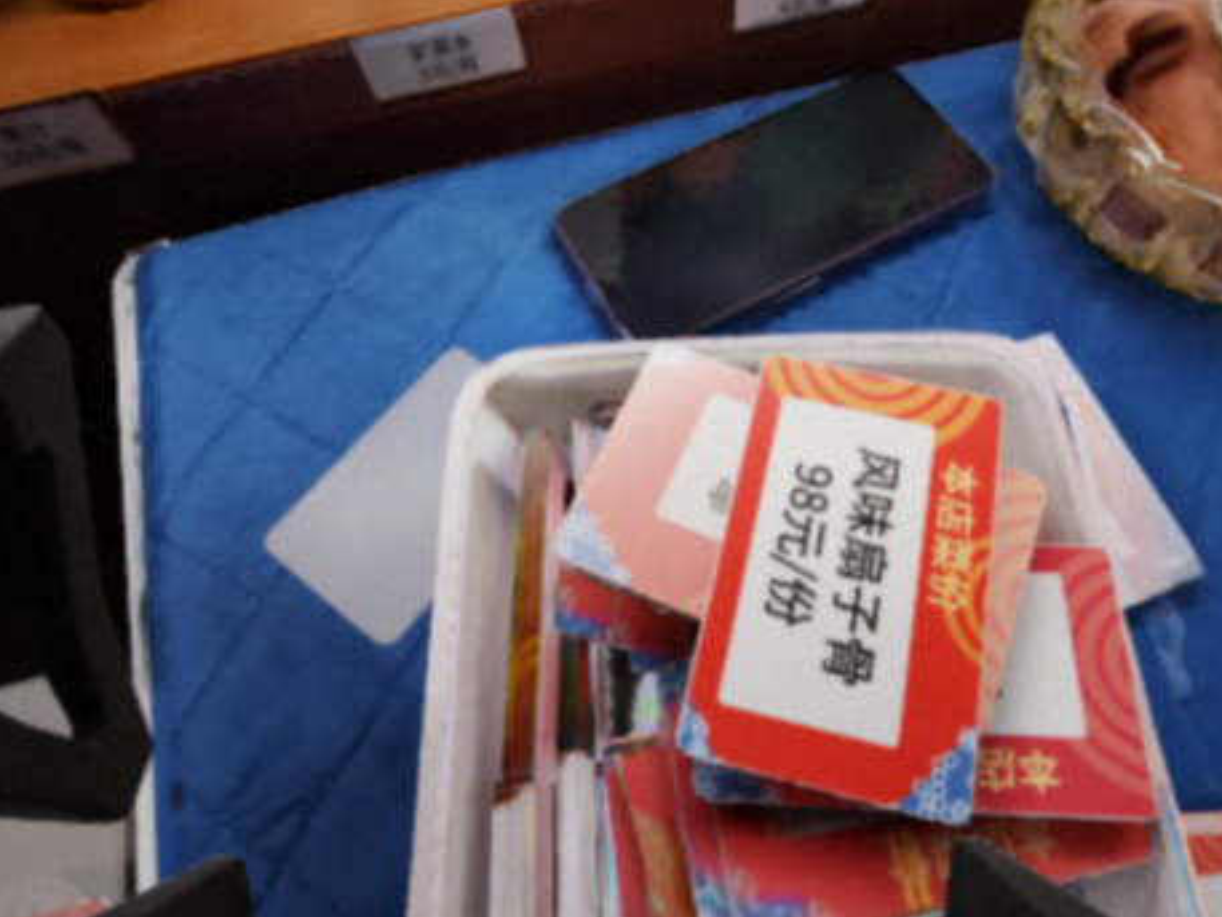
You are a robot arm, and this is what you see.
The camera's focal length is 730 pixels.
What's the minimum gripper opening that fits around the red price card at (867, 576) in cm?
5 centimeters
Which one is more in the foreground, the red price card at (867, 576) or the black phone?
the red price card
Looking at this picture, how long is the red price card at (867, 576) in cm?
9 centimeters
